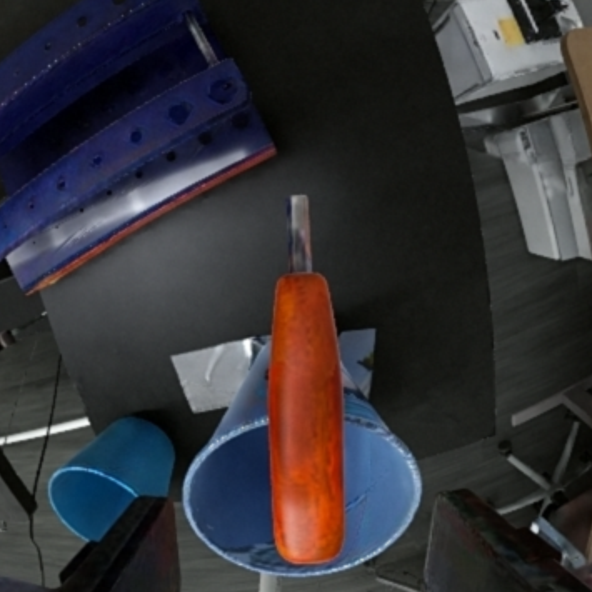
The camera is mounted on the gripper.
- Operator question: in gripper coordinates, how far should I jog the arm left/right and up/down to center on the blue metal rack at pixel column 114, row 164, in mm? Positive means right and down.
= (-78, -106)
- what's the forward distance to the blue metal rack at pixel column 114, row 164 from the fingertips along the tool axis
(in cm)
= 9.2
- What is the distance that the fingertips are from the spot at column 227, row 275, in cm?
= 20.3
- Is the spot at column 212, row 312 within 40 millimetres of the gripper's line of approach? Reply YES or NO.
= NO.
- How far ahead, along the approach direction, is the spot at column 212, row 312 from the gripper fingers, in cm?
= 19.5
